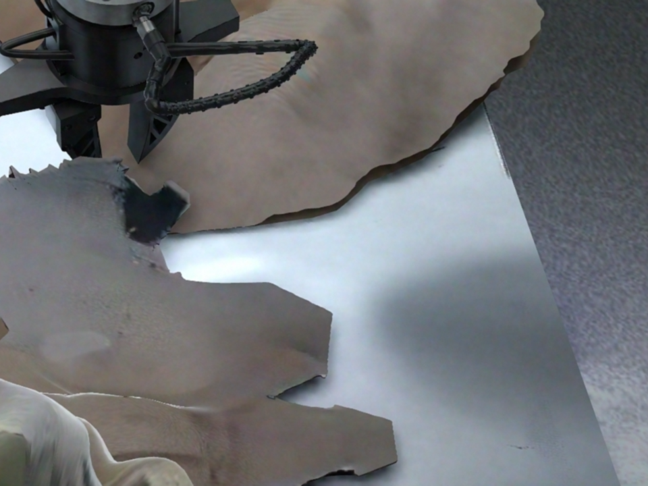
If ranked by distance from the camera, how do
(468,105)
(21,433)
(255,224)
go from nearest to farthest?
1. (21,433)
2. (255,224)
3. (468,105)

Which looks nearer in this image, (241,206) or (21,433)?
(21,433)

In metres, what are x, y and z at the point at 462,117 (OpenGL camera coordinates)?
(0.086, 0.078, -2.121)

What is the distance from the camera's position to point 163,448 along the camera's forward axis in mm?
1709

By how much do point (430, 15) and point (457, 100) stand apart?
7.8cm

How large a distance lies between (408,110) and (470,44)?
0.267 feet

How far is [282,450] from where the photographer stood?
1.74 meters

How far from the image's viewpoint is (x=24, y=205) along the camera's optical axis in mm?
1897

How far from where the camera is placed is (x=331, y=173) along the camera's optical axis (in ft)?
6.62

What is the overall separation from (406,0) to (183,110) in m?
0.39

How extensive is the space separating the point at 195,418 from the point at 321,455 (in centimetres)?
6.7

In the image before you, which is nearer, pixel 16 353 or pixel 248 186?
pixel 16 353

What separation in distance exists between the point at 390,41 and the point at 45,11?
33.0 cm

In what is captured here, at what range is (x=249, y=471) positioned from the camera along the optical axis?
1.72 m

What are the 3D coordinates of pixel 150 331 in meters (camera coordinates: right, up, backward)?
(-0.093, -0.047, -1.827)

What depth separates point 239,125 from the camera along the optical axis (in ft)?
6.60

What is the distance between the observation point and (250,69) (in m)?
2.04

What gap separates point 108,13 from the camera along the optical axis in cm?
182.6

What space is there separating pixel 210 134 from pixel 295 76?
8.5cm

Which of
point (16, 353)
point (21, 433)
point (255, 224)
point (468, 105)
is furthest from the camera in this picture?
point (468, 105)

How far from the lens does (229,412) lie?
1.77m

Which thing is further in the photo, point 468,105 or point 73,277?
point 468,105

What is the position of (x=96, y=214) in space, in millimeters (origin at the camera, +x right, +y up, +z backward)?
(-127, 16, -1911)
